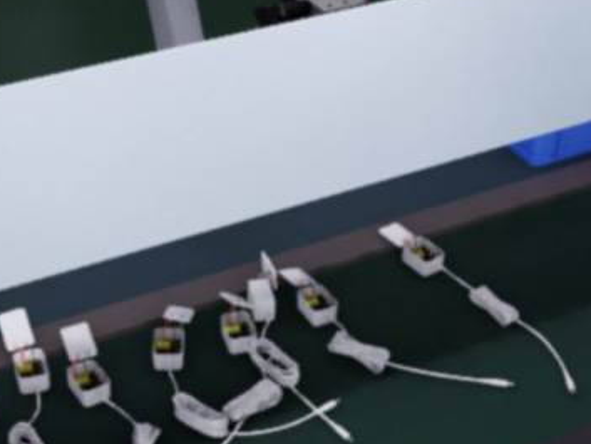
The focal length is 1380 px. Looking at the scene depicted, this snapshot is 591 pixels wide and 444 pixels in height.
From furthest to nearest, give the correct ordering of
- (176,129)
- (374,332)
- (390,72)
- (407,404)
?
(374,332) > (407,404) > (390,72) > (176,129)

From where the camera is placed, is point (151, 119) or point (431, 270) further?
point (431, 270)

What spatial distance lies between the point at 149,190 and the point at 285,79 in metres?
0.13

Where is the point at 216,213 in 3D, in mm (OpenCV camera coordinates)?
(-60, -6, 1047)

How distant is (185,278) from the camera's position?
173.2 cm

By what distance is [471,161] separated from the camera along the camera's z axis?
1981 mm

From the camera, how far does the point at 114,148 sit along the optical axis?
0.97 metres

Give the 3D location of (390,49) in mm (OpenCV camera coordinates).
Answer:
(72, -131, 1049)

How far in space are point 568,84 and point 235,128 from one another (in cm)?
32.0

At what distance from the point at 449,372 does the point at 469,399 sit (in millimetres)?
50

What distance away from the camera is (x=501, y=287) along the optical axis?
173.3 cm

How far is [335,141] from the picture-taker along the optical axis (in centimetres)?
106.9

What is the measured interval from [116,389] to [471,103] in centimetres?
62.4

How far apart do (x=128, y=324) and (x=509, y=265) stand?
49.8 centimetres

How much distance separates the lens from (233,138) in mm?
1017

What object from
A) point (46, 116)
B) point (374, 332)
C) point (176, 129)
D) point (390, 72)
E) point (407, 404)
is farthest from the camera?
point (374, 332)

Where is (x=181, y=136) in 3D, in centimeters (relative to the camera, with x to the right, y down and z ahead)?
(-8.2, -6.1, 99.3)

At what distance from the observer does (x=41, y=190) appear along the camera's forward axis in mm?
957

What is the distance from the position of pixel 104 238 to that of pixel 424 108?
0.913 feet

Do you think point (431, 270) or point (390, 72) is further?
point (431, 270)

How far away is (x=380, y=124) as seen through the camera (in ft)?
3.56

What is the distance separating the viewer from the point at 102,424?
1.51 meters

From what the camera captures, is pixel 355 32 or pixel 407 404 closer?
pixel 355 32
